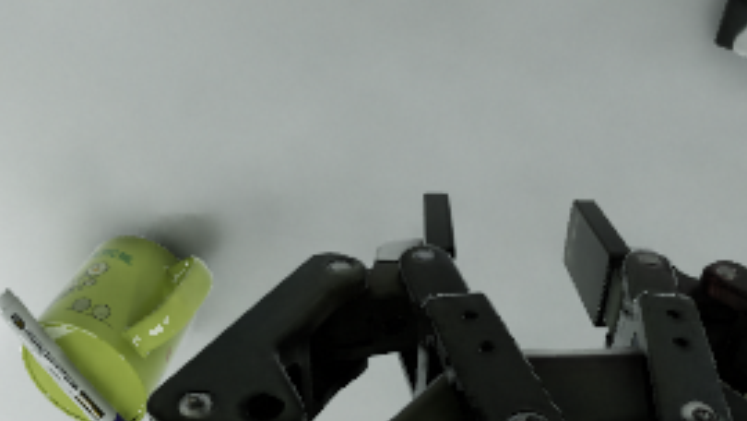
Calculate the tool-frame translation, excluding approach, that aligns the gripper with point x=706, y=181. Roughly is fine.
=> Shift 0.16 metres right and 0.04 metres down.
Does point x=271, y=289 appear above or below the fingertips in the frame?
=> In the frame, point x=271, y=289 is below the fingertips.
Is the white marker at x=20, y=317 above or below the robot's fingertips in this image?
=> In the image, the white marker at x=20, y=317 is below the robot's fingertips.
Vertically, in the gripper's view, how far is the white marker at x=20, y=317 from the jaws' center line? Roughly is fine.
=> Just 0.08 metres down.
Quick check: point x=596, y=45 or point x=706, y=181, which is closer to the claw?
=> It's point x=596, y=45 that's closer.
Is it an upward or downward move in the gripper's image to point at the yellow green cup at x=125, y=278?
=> That's a move down.
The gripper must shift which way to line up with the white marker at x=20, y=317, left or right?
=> Going by the photo, left.
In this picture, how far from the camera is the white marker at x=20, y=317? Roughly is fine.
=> The depth is 0.25 metres.
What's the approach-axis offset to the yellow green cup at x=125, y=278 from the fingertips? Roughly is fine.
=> Still 0.11 metres.
